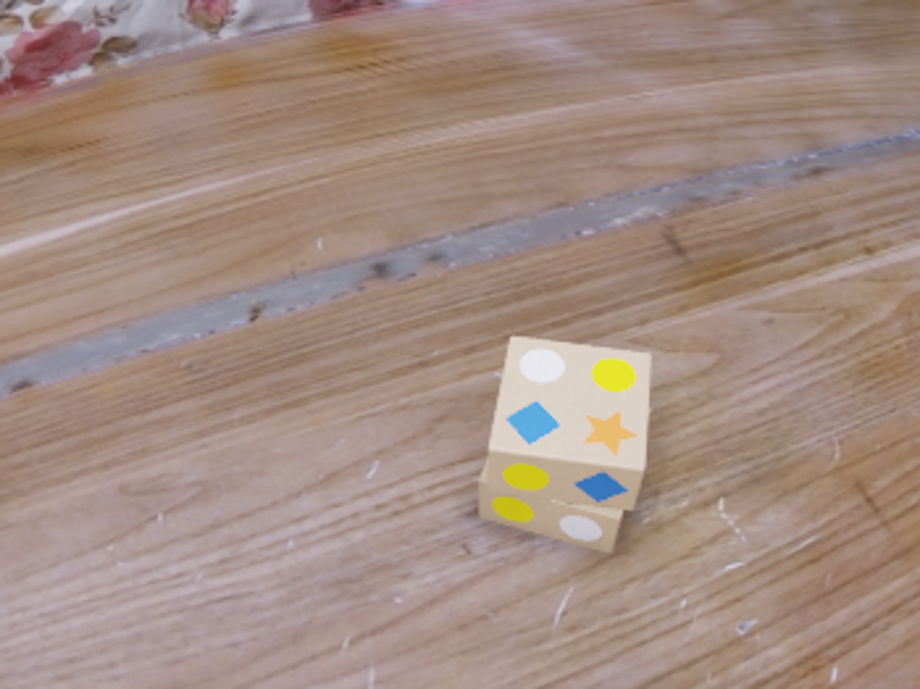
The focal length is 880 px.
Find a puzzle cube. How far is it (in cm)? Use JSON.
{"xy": [582, 456], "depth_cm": 27.0}
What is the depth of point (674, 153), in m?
0.459
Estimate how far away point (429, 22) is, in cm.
55.6
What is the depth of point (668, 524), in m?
0.311
